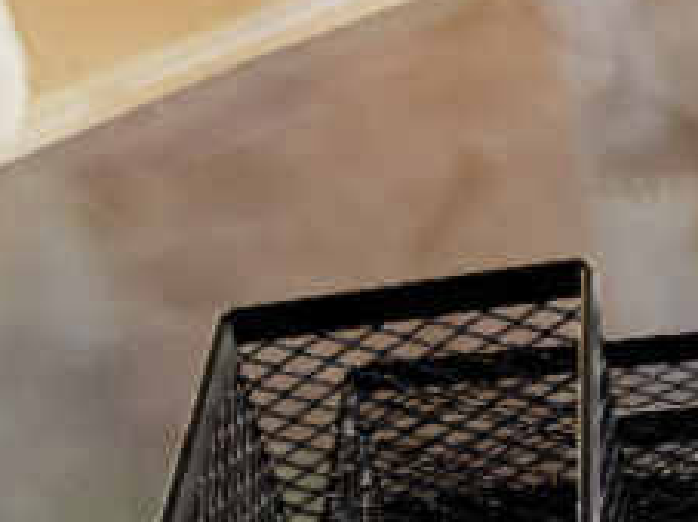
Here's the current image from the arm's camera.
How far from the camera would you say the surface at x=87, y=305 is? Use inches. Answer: About 17.1 inches.
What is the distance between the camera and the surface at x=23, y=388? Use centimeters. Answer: About 41.5 centimeters from the camera.
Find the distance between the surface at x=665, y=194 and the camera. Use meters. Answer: I'd estimate 0.422 meters.
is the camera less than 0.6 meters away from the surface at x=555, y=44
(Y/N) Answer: Y.
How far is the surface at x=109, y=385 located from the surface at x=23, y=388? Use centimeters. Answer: Estimated: 2.0 centimeters.
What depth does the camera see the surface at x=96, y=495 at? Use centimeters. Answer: I'd estimate 38.0 centimeters.
